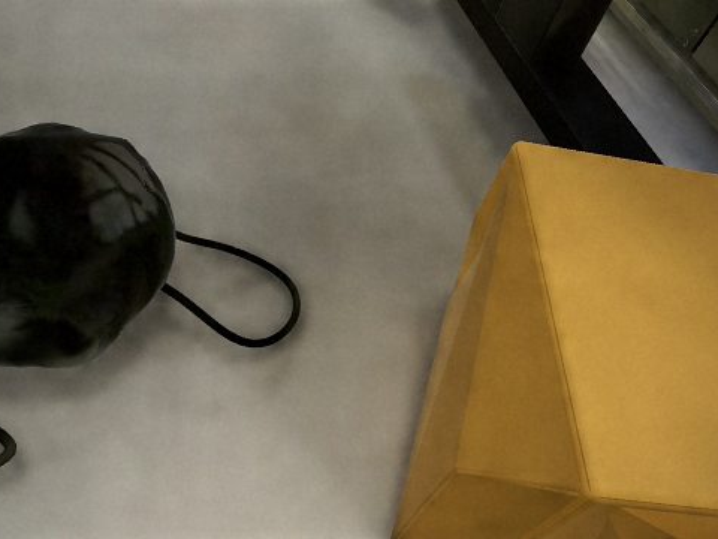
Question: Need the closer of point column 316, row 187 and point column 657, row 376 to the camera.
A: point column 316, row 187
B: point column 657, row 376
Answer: B

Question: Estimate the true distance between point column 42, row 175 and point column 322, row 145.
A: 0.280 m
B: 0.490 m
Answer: A

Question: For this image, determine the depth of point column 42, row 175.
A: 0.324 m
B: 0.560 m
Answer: A

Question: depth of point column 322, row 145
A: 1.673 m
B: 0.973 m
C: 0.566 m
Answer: C

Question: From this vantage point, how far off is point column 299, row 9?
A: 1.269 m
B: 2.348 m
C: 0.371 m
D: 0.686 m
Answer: D

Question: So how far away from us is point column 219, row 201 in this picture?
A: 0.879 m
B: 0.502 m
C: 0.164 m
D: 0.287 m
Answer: B

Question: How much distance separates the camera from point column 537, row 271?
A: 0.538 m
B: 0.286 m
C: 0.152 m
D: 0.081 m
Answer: B

